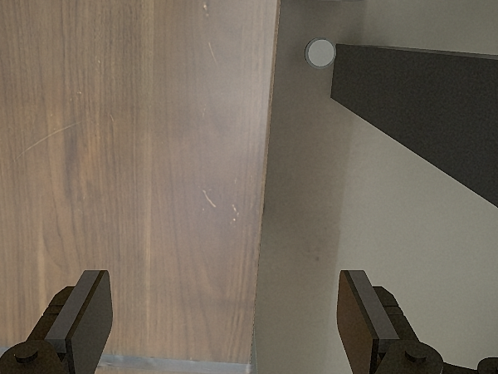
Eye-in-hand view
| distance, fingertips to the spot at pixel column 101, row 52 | 32.9 cm |
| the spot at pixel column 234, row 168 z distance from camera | 46.3 cm |
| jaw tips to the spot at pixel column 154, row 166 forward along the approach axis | 30.0 cm |
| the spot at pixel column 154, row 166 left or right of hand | Left |
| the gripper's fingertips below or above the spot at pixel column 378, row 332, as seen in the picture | Above |
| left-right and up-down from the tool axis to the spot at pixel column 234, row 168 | Right by 0.5 cm, then down by 5.4 cm |
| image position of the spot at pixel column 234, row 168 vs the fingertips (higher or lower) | Higher |
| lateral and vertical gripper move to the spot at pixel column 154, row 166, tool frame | Left by 7.1 cm, then down by 5.2 cm |
